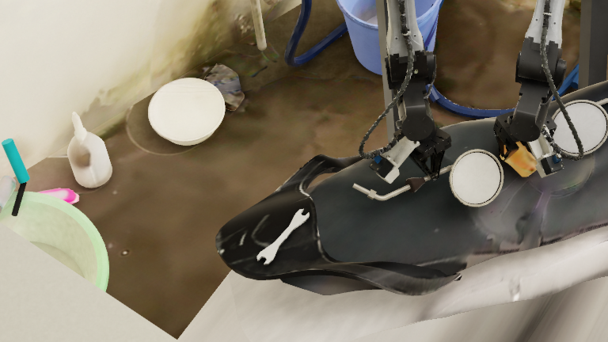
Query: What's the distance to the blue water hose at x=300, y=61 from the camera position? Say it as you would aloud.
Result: five hundred forty-six centimetres
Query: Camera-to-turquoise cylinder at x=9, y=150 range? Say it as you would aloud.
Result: five hundred fifteen centimetres
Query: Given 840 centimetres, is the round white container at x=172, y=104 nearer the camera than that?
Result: yes
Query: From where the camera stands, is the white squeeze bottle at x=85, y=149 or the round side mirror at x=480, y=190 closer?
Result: the round side mirror
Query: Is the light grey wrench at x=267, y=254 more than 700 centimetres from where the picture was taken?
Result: no
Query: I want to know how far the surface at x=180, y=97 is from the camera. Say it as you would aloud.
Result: five hundred forty-three centimetres
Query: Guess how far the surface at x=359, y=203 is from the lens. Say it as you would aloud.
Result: four hundred twenty-eight centimetres
